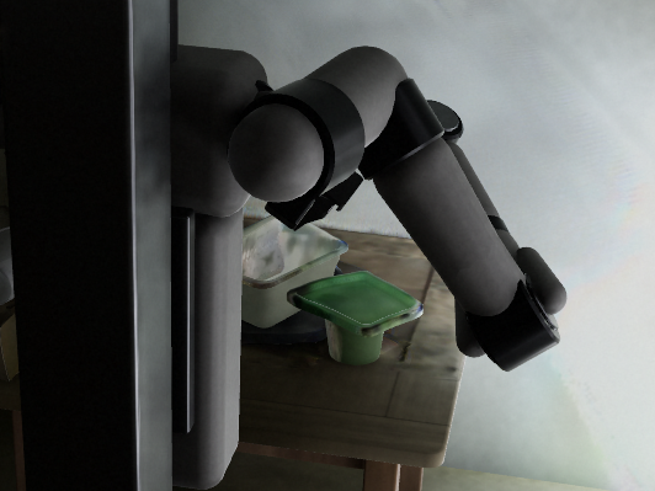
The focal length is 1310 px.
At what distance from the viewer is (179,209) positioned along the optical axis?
3.686 ft

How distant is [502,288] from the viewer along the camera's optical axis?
48.28 inches

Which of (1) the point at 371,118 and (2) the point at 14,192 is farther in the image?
(1) the point at 371,118

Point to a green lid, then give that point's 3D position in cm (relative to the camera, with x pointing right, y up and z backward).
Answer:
[337, 299], at (1.3, -6.8, -163.8)

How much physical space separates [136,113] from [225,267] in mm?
237

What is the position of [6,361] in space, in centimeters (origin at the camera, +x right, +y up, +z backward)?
(-38.0, -13.7, -155.3)

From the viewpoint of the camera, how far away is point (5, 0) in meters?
0.937

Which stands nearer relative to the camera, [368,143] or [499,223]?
[368,143]

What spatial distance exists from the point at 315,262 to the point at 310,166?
669 mm

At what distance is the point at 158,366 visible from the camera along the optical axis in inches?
43.45

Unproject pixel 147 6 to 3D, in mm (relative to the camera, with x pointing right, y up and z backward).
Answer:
(-132, 174, -959)

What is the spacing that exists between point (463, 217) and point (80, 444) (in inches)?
15.78

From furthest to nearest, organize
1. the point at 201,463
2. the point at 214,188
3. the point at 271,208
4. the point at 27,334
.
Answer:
the point at 271,208 → the point at 201,463 → the point at 214,188 → the point at 27,334

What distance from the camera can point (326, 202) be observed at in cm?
154.7

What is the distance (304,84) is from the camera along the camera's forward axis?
1.100 metres

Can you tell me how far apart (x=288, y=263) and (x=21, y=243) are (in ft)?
2.829

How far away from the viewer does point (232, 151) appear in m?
1.061

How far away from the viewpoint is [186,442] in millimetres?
1226
